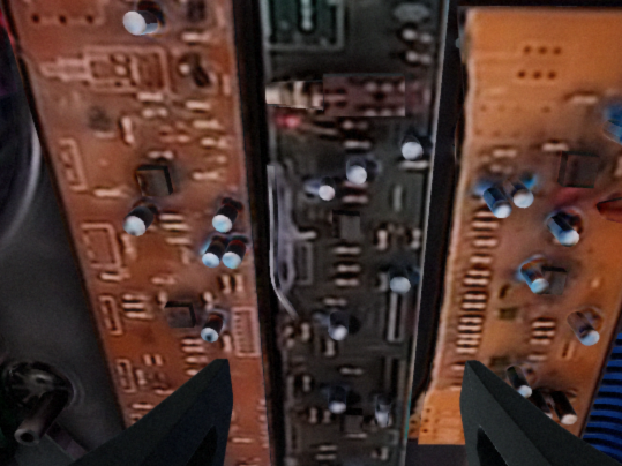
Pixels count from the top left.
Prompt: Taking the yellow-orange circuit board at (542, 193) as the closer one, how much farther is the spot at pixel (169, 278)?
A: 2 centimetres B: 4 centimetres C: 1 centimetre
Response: A: 2 centimetres

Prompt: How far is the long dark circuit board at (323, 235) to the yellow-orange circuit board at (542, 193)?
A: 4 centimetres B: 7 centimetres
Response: B: 7 centimetres

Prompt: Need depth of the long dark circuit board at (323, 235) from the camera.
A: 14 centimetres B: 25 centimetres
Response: A: 14 centimetres

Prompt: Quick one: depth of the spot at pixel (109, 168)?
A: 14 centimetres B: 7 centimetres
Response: A: 14 centimetres

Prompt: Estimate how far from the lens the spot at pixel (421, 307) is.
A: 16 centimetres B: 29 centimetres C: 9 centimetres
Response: A: 16 centimetres

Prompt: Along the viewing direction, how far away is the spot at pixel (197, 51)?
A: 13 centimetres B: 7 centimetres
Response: A: 13 centimetres

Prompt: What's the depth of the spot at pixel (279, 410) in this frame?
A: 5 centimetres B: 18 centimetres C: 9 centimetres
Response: B: 18 centimetres

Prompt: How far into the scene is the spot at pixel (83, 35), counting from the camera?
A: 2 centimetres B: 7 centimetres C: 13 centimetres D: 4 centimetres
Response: C: 13 centimetres

